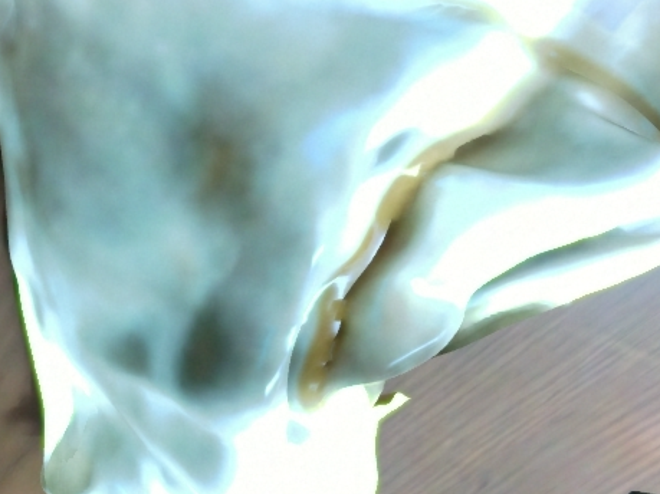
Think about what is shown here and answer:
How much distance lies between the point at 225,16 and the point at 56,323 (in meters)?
0.091

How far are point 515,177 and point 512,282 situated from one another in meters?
0.021

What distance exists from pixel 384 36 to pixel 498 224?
37mm

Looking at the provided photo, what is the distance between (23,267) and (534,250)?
0.117 metres

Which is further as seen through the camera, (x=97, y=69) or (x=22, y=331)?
(x=22, y=331)

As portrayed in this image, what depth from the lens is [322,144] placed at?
10.1cm

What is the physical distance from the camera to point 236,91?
10.2 centimetres

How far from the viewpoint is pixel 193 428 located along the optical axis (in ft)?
0.424

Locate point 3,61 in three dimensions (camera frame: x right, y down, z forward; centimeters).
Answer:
(-6.8, -3.9, 11.5)

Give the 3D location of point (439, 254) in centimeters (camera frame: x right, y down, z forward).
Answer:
(1.8, 0.2, 10.8)

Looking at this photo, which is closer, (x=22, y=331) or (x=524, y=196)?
(x=524, y=196)

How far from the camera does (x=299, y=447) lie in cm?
14.1

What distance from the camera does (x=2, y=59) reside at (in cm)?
11.5

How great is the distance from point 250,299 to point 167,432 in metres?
0.053

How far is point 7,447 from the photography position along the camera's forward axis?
0.184 metres

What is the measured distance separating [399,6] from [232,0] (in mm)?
28

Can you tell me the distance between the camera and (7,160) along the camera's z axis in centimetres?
12.6

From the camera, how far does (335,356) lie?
0.366 ft

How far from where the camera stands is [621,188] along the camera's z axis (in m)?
0.101

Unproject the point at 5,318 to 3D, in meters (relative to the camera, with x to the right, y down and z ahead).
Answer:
(-0.095, 0.020, 0.155)
